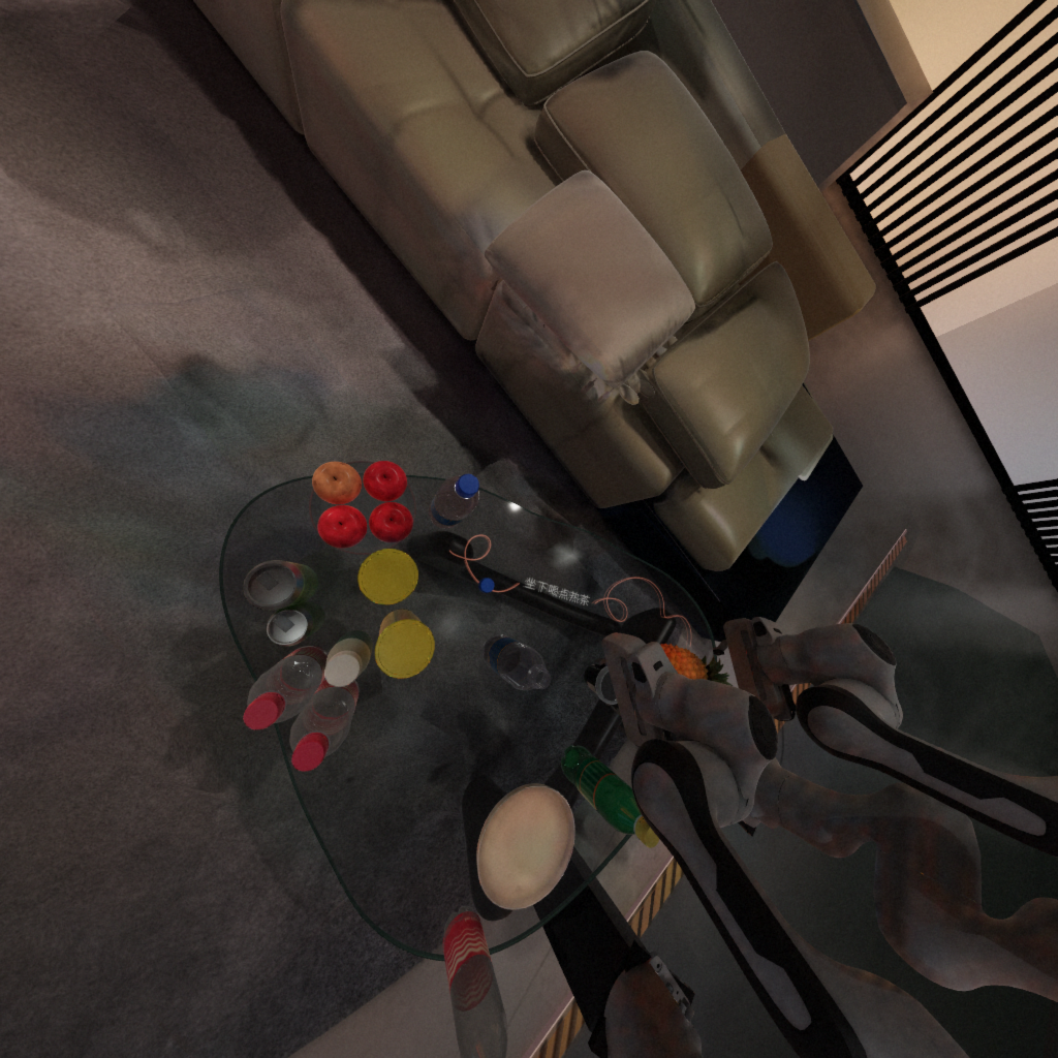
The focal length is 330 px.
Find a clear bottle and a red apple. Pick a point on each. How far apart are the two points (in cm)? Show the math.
Clear bottle: pixel (465, 927), depth: about 52.3 cm
Red apple: pixel (376, 484), depth: about 54.4 cm
Gap across the image: about 73.0 cm
Depth gap = 54.4 - 52.3 = 2.1 cm
Straight-line distance = sqrt(gap across the image^2 + depth gap^2) = sqrt(73.0^2 + 2.1^2) = 73.0 cm
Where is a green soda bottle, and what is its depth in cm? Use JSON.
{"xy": [616, 806], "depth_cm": 51.3}
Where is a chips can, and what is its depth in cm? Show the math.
Location: (377, 584)
Edge pixels: (387, 548), (387, 604)
Size in the image = 604 - 548 = 56 px
Physical size: about 7.0 cm
Distance = focal length * physical size / size in the image = 330 * 7.0 / 56 = 41.2 cm
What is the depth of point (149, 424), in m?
0.786
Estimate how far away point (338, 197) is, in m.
1.038
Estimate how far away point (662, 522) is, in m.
1.059
